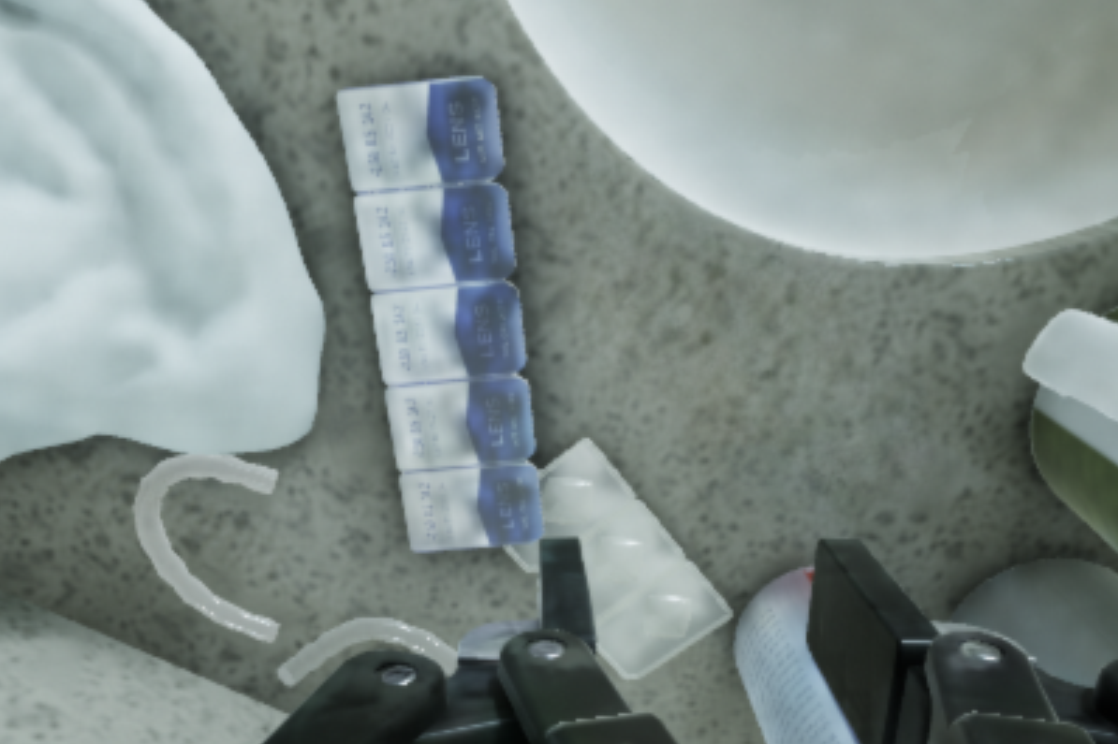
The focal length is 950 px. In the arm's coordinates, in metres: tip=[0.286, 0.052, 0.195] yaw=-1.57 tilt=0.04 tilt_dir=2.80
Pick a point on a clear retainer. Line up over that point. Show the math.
Clear retainer: pixel (344, 638)
Where the gripper would land: (618, 365)
Offset right in the picture ≈ -0.093 m
Offset up in the picture ≈ -0.099 m
Picture right, in the arm's axes = (cos(yaw), sin(yaw)) = (cos(-1.57), sin(-1.57)) = (0.001, -1.000)
Picture up, in the arm's axes = (-sin(yaw), cos(yaw)) = (1.000, 0.001)
Move = offset right · picture right + offset up · picture up = -0.093 · (0.001, -1.000) + (-0.099) · (1.000, 0.001) = (-0.099, 0.093) m
Target = tip + move = (0.286, 0.052) + (-0.099, 0.093) = (0.187, 0.145) m
Distance to move = √((-0.099)² + 0.093²) = 0.136 m
Lined up before the move (within 0.02 m)? 0.136 ≥ 0.02, so no
